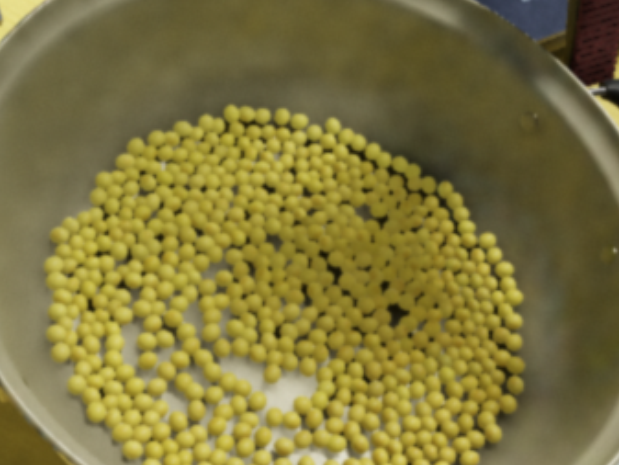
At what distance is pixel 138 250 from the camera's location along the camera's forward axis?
1.830 feet

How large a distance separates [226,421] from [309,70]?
0.165m

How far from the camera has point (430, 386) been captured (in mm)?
555

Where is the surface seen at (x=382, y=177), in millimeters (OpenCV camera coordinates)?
(32, -24, 607)

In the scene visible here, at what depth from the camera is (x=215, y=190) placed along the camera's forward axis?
59.2 cm

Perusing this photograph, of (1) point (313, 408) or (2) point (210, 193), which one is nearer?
(1) point (313, 408)

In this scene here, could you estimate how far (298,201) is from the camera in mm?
592

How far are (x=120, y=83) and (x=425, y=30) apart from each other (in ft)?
0.428

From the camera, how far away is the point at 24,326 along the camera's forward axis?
522 millimetres

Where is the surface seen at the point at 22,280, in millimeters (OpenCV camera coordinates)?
(-108, 18, 533)

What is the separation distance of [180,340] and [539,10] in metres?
0.229

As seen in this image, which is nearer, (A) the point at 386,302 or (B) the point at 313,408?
(B) the point at 313,408

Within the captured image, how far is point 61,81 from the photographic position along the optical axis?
0.547 metres

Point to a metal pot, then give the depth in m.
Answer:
(434, 96), 0.607 m

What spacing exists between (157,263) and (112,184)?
0.136 ft

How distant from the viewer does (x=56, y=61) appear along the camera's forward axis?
0.535 metres

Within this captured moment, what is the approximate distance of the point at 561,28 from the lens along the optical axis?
0.630m
